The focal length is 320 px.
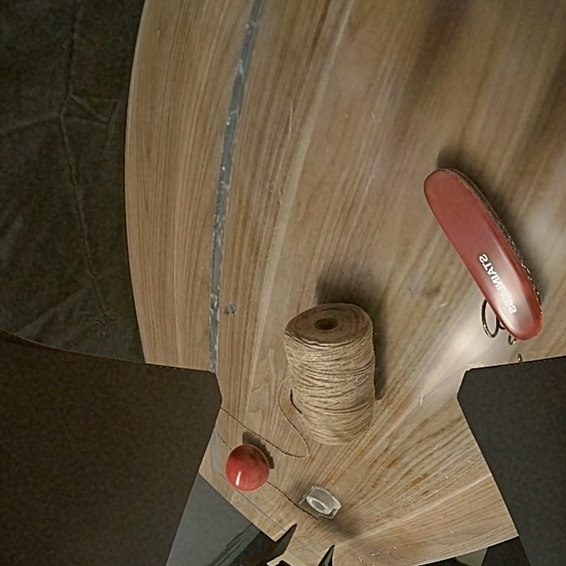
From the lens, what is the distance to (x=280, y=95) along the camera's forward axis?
0.226 metres

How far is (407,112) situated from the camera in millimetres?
170

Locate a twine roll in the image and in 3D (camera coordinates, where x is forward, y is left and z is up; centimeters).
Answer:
[342, 391], at (21.4, -4.2, -7.8)

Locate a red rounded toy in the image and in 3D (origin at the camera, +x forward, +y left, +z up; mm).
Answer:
(250, 470), at (439, 60, -295)

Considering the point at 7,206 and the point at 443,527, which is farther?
the point at 7,206

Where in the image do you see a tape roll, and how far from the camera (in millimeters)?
(324, 503), 387 millimeters

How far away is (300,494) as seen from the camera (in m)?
0.467

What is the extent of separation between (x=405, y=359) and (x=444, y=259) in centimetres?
9.2

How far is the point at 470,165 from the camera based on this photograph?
0.157 m

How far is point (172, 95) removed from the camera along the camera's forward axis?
0.316 metres

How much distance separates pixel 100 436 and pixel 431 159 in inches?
8.07

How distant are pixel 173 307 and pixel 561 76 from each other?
0.527 meters

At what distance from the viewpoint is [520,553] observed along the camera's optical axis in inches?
13.21

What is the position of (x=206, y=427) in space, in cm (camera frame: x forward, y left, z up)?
(7.7, 2.1, -3.8)

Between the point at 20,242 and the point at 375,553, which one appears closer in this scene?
the point at 20,242

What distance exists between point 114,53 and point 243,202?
1.130 feet

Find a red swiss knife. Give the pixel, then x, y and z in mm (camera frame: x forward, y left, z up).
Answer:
(501, 286), at (142, -117, 0)

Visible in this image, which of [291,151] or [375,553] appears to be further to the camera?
[375,553]

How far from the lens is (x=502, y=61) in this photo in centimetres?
11.8

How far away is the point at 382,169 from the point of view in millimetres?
196

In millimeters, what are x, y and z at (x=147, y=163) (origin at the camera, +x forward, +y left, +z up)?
(398, 193, 168)
